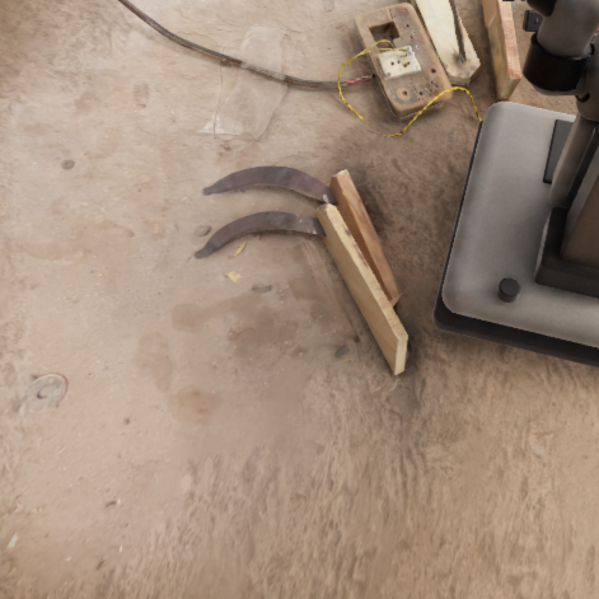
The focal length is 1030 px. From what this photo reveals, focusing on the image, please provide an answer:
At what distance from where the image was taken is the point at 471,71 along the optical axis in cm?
231.2

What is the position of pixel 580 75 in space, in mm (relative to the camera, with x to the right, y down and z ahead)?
(442, -352, 1622)

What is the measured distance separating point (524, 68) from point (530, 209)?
394 mm

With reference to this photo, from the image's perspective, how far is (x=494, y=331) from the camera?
197.9cm

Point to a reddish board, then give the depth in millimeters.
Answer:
(499, 57), 2293 millimeters

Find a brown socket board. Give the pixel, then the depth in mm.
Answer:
[424,69], 2298 mm

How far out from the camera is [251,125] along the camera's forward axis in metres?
2.29

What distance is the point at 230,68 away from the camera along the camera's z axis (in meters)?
2.35

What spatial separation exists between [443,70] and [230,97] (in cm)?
47.8

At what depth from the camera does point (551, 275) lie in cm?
186.2

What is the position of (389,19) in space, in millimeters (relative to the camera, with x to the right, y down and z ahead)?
(206, -639, 2355)

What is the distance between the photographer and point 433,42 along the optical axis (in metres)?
2.35

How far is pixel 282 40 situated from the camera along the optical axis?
239.5 cm

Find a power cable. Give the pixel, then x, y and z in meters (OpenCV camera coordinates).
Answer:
[126,3], at (-0.403, -0.691, 2.404)

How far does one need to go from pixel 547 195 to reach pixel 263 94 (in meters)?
0.70

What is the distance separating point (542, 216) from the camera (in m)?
1.97

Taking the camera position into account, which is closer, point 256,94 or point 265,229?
point 265,229

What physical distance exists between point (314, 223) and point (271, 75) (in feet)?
1.30

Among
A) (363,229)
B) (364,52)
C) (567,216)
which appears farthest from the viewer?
(364,52)

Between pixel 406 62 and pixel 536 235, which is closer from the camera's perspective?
pixel 536 235

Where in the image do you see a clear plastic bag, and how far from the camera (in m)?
(257,96), 2.318 m
